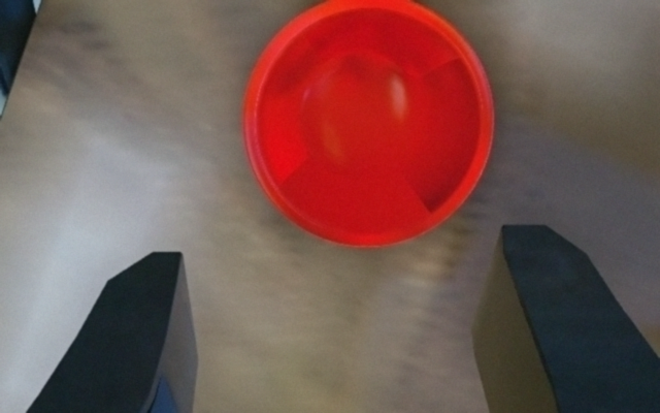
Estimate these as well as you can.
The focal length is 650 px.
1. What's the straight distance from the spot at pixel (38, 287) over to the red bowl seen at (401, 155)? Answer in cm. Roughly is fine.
Straight line: 9 centimeters.
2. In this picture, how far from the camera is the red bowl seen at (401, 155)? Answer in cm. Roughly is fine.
The depth is 14 centimeters.
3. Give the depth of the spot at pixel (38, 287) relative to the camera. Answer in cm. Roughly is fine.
It's roughly 16 centimeters from the lens.
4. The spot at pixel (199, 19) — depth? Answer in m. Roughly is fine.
0.14 meters, roughly.
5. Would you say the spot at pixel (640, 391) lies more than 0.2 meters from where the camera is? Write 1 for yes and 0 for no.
0
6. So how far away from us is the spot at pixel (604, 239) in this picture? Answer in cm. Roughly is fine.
Maybe 15 centimeters.
